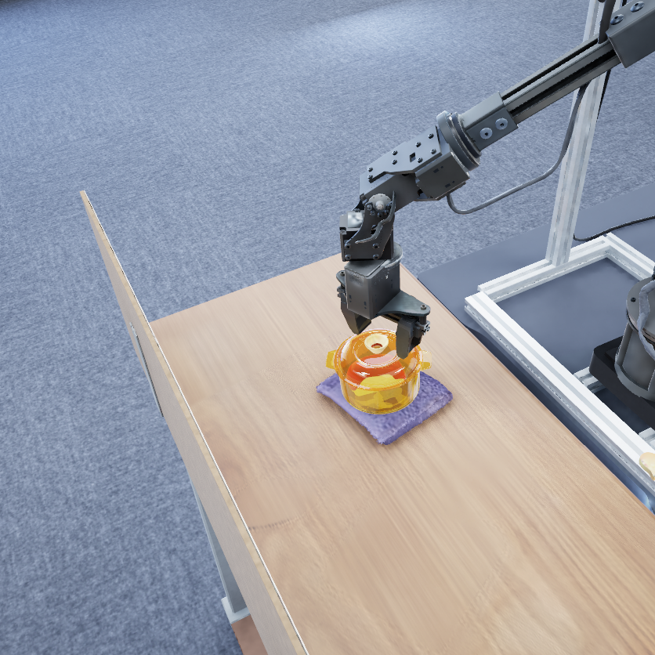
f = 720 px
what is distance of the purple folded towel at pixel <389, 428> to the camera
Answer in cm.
71.1
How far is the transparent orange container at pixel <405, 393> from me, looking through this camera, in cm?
71.2
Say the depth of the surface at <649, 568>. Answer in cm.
61.0
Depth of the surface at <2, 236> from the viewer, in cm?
229.2
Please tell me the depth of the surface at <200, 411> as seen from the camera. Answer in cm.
76.1
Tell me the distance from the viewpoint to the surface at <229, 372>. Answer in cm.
80.1
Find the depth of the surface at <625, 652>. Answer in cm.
56.3
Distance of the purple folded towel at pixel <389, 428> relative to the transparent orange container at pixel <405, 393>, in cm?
3.8
